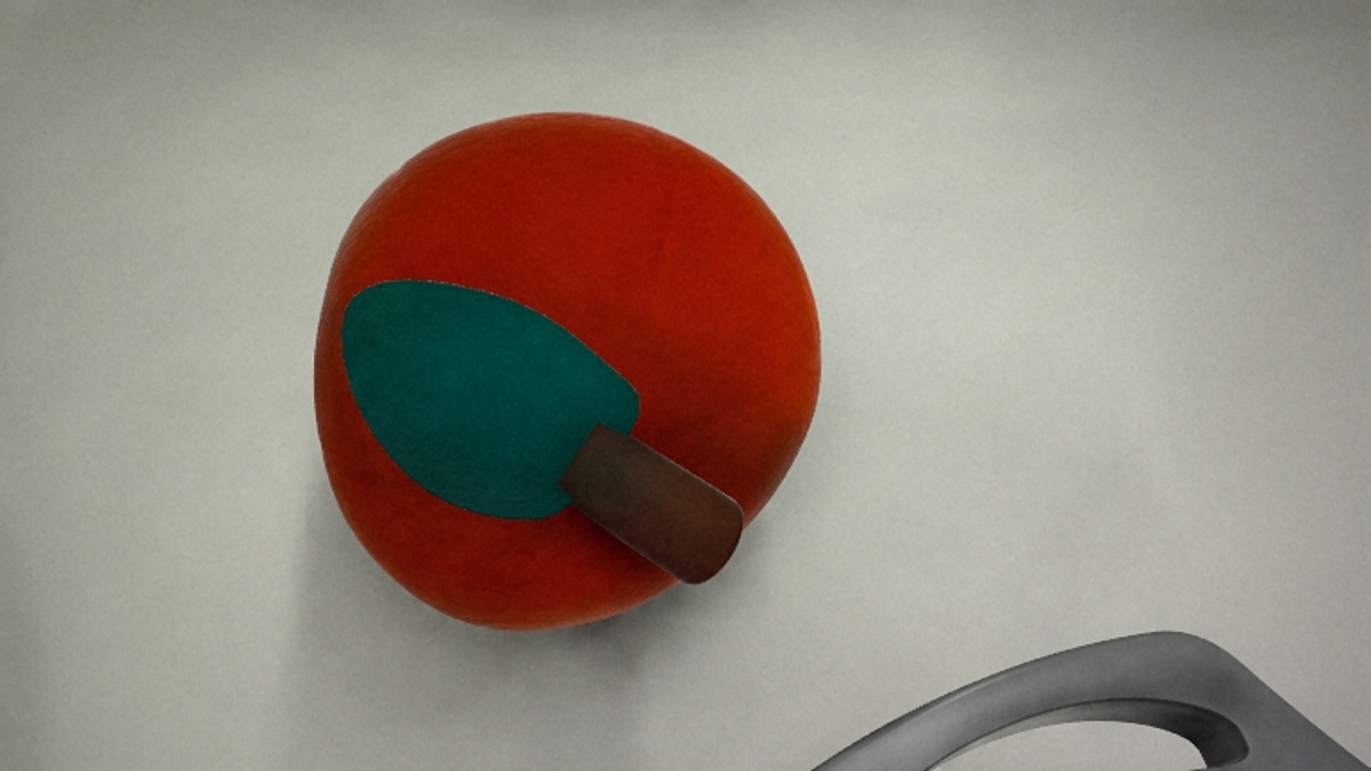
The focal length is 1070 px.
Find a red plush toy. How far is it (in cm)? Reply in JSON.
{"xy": [488, 404], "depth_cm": 12.9}
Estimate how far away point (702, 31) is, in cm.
28.5
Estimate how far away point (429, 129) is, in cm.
27.0
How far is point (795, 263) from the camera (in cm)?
16.3
